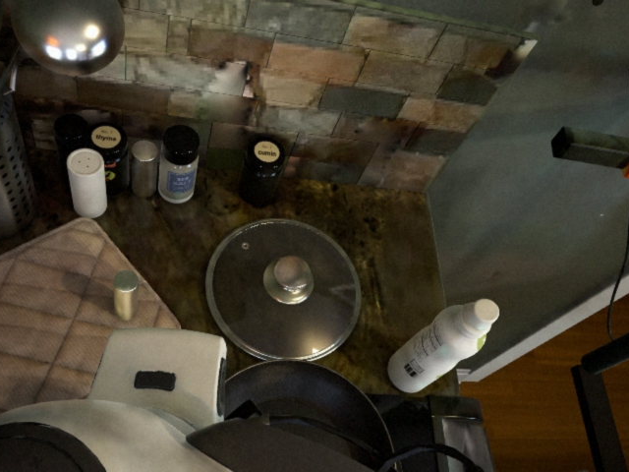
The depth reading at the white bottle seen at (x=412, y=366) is 661 millimetres.
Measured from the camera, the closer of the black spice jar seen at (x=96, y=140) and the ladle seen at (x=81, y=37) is the ladle.
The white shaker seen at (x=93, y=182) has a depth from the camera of 663 millimetres.
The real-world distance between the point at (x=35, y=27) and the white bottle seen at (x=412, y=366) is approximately 487 millimetres.
